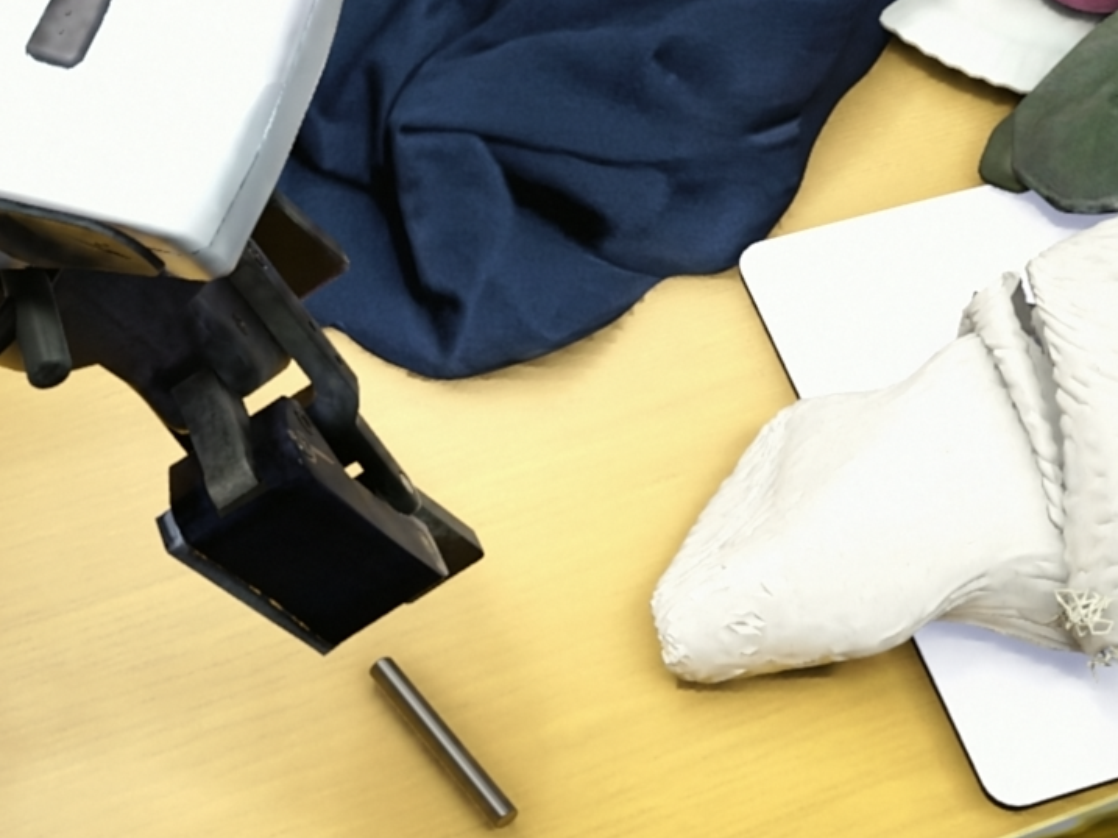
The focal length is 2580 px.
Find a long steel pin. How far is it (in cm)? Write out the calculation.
Position in the image: (456, 762)
Endpoints: (375, 660), (510, 823)
Size in the image = sqrt((510 - 375)**2 + (823 - 660)**2) = 212 px
Real size ~ 6.0 cm
Depth = focal length * real size / size in the image = 2580 * 6.0 / 212 = 73.0 cm
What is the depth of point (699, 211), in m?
0.789
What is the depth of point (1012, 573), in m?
0.688
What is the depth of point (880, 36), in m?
0.841
